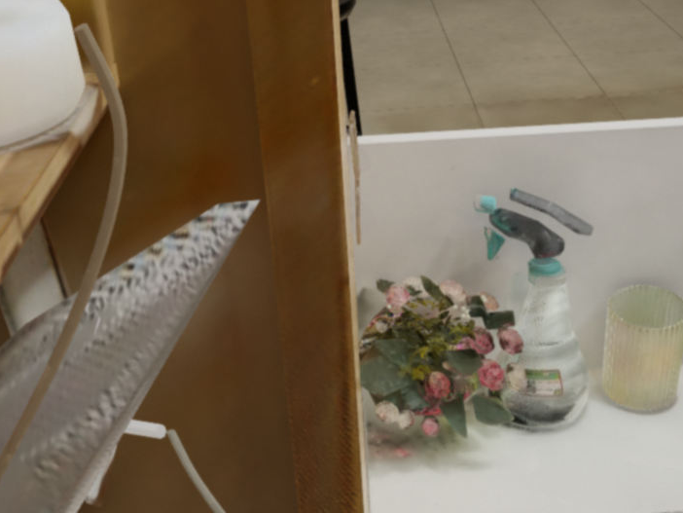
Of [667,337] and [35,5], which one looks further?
[667,337]

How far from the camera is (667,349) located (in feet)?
2.69

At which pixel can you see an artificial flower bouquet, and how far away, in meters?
[446, 374], 0.806 meters

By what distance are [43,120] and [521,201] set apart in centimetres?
51.4

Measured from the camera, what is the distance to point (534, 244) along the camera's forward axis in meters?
0.80

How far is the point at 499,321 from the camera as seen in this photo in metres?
0.82

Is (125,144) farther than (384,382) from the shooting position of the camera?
No

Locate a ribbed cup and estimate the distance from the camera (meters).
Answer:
(631,357), 0.829 meters

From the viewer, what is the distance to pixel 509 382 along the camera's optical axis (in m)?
0.81

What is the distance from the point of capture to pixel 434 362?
80.8cm

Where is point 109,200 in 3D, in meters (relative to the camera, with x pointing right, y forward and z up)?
(-0.064, 0.269, 0.016)

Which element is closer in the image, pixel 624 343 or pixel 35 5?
pixel 35 5

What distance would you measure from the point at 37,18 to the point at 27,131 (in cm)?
3.6

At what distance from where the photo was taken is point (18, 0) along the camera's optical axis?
31.6 centimetres

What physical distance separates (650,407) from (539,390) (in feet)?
0.35

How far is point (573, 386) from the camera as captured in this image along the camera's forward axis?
825 mm

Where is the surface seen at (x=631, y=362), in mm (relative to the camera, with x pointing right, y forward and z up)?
(244, 831, -89)

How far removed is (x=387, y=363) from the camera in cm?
77.7

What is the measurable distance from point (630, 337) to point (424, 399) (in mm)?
187
